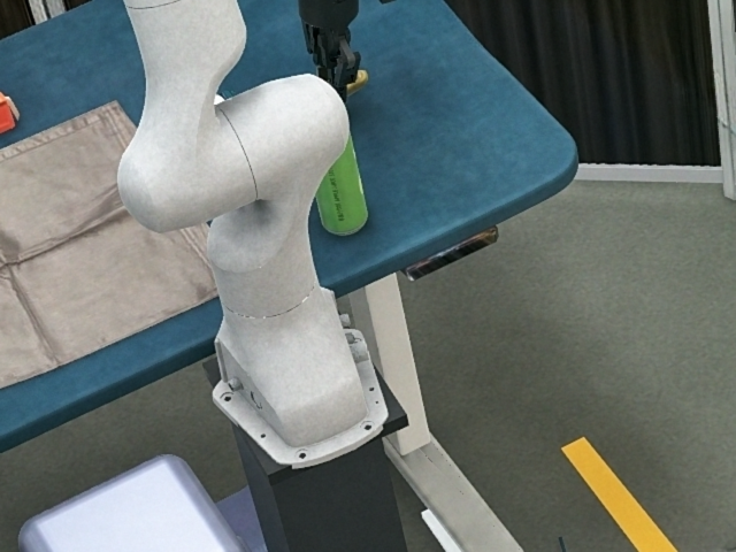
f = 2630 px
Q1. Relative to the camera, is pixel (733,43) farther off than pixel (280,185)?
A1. Yes.

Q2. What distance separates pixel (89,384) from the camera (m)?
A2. Approximately 3.06 metres.

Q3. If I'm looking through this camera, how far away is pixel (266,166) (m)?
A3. Approximately 2.74 metres.

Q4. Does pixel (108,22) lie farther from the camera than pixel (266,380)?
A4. Yes.

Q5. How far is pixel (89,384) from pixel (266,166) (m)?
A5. Approximately 0.46 metres.

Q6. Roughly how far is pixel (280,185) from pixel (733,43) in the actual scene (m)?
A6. Approximately 1.36 metres.

